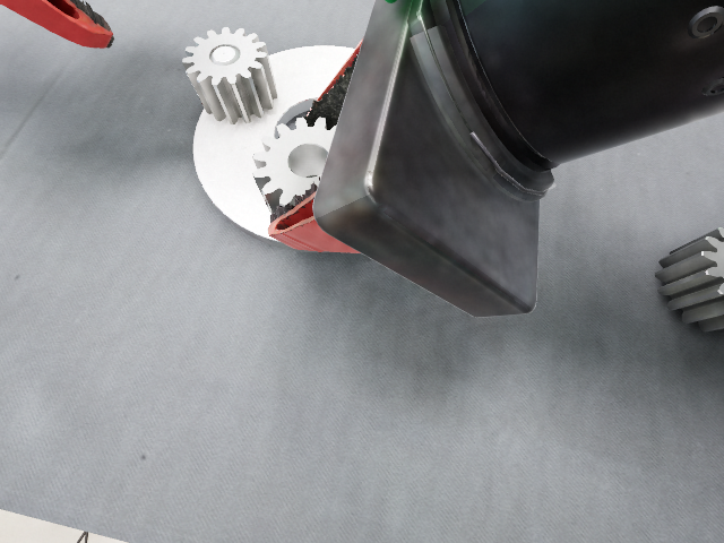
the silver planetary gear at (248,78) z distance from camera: 167 mm.
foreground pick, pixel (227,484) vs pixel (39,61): Pixel (227,484).
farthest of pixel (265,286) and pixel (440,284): Pixel (265,286).
